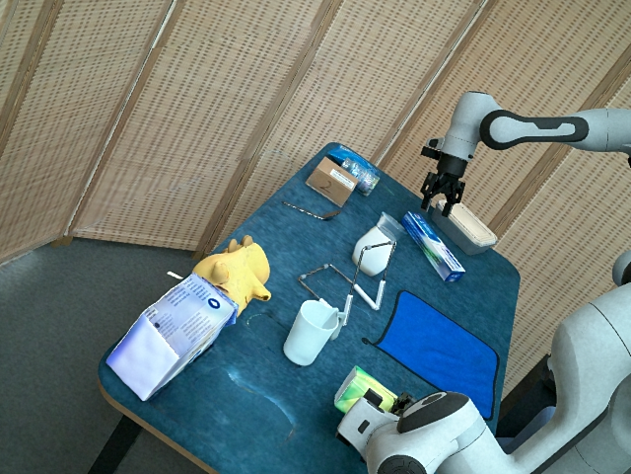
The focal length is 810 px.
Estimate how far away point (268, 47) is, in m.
2.471
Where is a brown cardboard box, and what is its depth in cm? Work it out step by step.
Pixel: (328, 179)
Edges: (314, 169), (349, 193)
Size in pixels = sqrt((349 - 314)^2 + (193 - 169)^2) = 42 px
Actual size: about 11.1 cm
Depth = focal length * actual size / size in pixels = 810 * 11.1 / 42 = 214.1 cm
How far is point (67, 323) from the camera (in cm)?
240.0
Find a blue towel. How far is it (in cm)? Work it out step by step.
Pixel: (415, 319)
Edges: (389, 318), (495, 386)
Size in pixels = sqrt((495 - 389)^2 + (386 - 318)^2) = 126 px
Actual size: about 29.1 cm
Depth = focal length * actual size / size in pixels = 810 * 29.1 / 126 = 187.1 cm
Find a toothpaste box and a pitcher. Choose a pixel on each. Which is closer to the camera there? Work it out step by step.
Toothpaste box: at (442, 256), depth: about 215.3 cm
Pitcher: at (319, 319), depth: about 157.8 cm
Depths: 157.8 < 215.3
Closer to the camera: pitcher
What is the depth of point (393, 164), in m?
2.961
